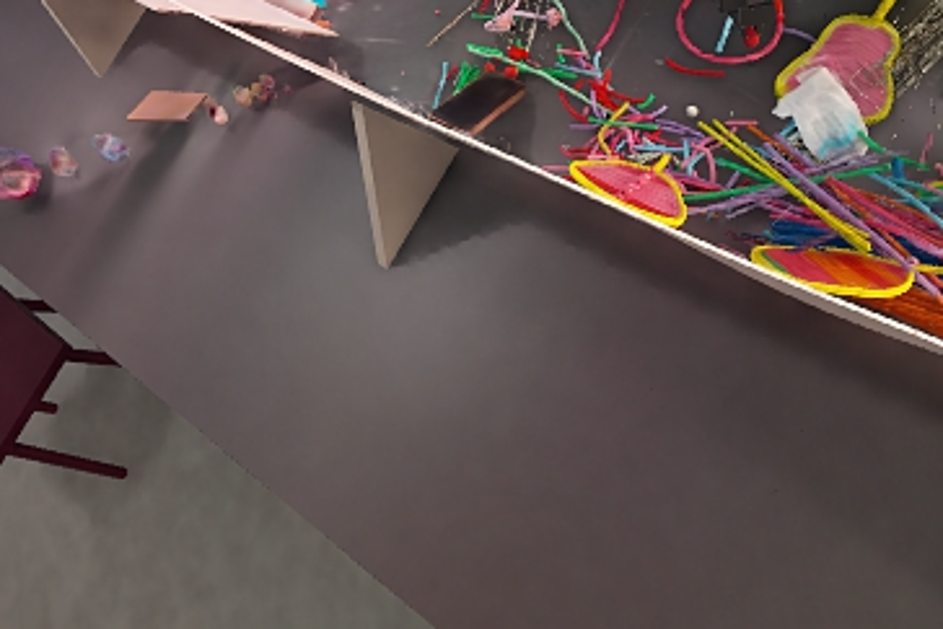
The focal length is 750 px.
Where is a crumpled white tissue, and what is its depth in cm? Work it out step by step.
Pixel: (830, 115)
Edge pixels: (803, 142), (849, 96)
Size in pixels = sqrt((849 - 803)^2 + (142 - 96)^2) = 65 px
True size ≈ 8.9 cm
Distance from the camera = focal length * true size / size in pixels = 750 * 8.9 / 65 = 102.7 cm
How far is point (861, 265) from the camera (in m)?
0.950
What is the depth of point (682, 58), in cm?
118.8
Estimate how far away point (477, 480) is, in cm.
112.0
